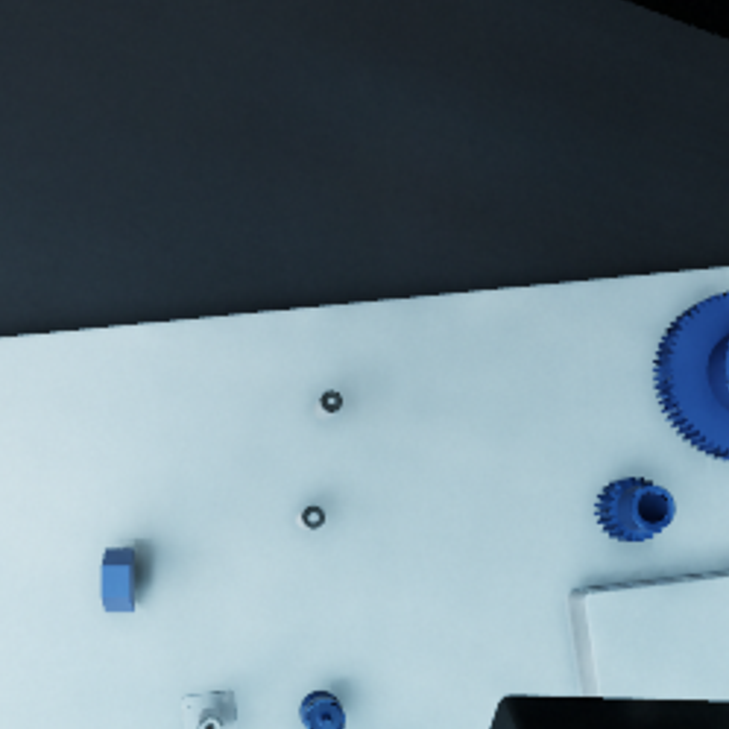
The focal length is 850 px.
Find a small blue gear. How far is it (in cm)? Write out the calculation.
Position in the image: (636, 496)
Edge pixels: (635, 477), (635, 540)
Size in pixels = 540 - 477 = 63 px
True size ≈ 2.2 cm
Depth = focal length × true size / size in pixels = 850 × 2.2 / 63 = 29.7 cm
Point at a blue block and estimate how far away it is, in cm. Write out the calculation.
Position in the image: (115, 572)
Edge pixels: (117, 547), (117, 611)
Size in pixels = 611 - 547 = 64 px
True size ≈ 2.1 cm
Depth = focal length × true size / size in pixels = 850 × 2.1 / 64 = 27.9 cm
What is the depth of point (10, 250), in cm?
31.2
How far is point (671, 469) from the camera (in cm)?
30.9
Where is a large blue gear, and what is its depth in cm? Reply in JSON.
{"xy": [724, 396], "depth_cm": 29.8}
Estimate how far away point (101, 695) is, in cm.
29.0
